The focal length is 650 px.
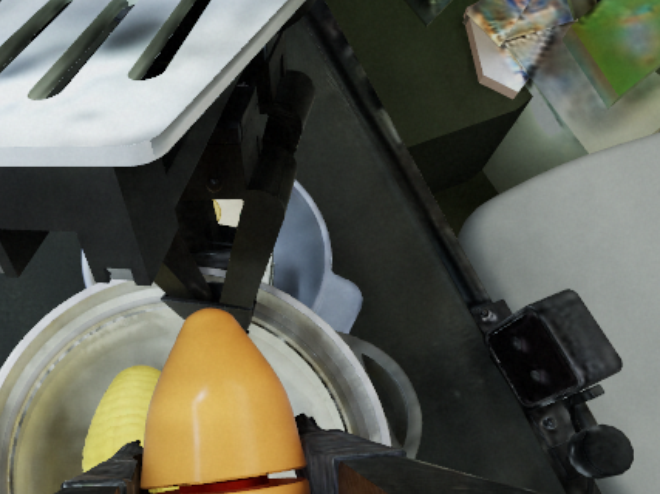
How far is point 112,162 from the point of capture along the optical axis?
8.5 centimetres

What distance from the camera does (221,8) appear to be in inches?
4.58

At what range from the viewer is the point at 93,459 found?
0.191 metres

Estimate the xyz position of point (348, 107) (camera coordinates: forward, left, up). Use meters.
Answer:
(0.430, -0.007, 0.086)

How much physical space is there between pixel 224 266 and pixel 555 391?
0.199m

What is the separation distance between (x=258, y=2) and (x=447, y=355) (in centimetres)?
27.9

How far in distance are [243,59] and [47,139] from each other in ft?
0.111

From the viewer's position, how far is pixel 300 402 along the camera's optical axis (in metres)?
0.241

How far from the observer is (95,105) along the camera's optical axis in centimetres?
9.2

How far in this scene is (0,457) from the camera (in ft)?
0.552

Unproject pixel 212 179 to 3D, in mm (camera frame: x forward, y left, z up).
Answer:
(141, 26, 14)

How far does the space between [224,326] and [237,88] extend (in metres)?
0.053

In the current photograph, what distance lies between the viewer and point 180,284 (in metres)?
0.179

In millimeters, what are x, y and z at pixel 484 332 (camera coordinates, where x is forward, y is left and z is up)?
(375, -80, -49)

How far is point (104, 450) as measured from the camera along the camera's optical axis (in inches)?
7.49

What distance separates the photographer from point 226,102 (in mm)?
136
